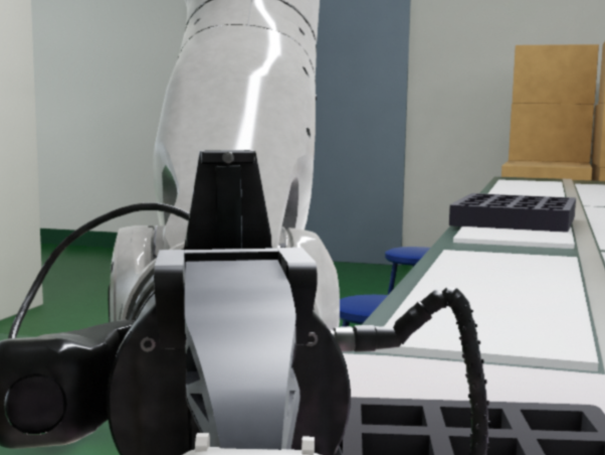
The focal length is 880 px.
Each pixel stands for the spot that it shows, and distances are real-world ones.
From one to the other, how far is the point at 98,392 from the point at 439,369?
784 mm

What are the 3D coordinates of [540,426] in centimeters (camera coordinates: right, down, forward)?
(21.5, 18.0, 78.8)

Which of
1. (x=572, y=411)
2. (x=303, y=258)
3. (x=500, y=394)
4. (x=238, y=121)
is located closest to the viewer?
(x=303, y=258)

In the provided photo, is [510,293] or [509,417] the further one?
[510,293]

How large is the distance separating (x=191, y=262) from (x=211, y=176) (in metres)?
0.027

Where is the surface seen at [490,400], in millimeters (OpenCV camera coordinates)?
(197, 180, 912)

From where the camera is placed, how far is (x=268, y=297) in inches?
7.88

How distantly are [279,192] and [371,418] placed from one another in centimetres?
43.8

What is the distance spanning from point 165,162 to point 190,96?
4.0 centimetres

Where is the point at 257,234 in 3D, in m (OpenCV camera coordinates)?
(-0.013, 0.002, 0.249)

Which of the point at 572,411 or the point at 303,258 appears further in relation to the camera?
the point at 572,411

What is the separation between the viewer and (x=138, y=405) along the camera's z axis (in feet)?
0.846

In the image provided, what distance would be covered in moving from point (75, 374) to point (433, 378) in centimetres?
75.8

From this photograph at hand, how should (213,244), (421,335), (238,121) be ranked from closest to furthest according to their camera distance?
(213,244)
(238,121)
(421,335)

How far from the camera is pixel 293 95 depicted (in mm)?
454

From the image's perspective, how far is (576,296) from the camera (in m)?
1.450

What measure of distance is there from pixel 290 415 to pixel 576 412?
665 mm

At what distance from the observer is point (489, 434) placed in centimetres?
72.3

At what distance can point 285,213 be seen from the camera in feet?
1.524

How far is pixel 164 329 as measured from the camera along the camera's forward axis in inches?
8.77

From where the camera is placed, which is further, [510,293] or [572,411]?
[510,293]

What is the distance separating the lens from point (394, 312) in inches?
53.61

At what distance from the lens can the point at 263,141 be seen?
0.426 m
